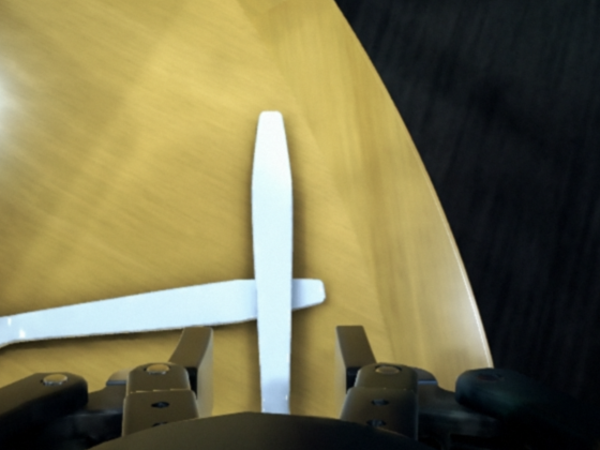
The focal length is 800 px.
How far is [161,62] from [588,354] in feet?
2.151

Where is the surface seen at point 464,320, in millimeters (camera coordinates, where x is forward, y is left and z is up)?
(257, -53, -31)

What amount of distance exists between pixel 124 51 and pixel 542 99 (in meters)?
0.690

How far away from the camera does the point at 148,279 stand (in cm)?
25.8

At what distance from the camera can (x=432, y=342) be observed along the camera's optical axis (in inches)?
10.03

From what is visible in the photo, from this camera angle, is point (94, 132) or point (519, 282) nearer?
point (94, 132)

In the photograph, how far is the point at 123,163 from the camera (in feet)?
0.881

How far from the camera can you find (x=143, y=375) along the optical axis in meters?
0.152

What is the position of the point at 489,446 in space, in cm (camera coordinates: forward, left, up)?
(14.9, -3.5, -4.1)

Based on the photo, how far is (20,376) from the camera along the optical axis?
0.249 m

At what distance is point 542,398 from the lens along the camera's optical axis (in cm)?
14.0

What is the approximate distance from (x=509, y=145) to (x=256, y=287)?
0.670m

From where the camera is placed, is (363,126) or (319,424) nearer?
(319,424)

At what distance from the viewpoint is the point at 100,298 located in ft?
0.840

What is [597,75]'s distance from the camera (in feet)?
2.925

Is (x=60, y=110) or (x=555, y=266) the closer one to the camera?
(x=60, y=110)

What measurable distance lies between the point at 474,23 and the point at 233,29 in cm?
67.7
